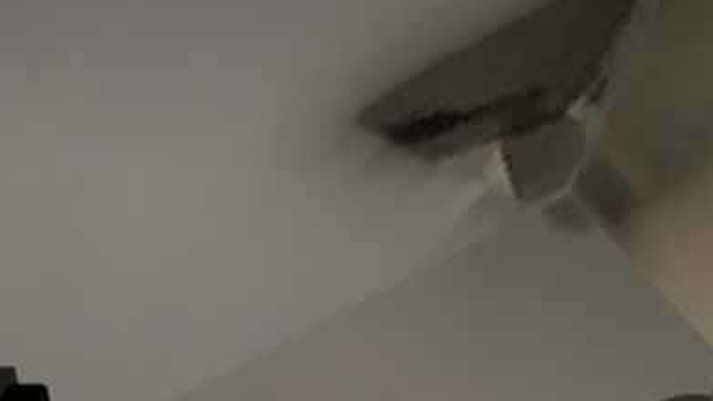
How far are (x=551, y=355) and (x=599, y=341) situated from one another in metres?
0.048

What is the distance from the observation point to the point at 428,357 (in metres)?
1.002

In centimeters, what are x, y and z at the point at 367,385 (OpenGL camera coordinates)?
(0.9, -14.9, -98.0)

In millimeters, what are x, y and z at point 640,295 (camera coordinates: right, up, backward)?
(254, -85, -1066)

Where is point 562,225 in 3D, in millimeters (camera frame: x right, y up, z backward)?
(191, -23, -1106)

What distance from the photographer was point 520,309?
1.042 meters

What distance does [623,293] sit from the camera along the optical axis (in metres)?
1.066

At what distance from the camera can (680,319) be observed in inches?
41.54

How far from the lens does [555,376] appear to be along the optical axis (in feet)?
3.295

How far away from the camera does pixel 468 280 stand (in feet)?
3.462

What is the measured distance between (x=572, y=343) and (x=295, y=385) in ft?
0.786

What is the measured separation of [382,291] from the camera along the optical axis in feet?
3.405

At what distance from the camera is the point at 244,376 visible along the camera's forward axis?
0.973 meters

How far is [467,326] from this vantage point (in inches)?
40.37
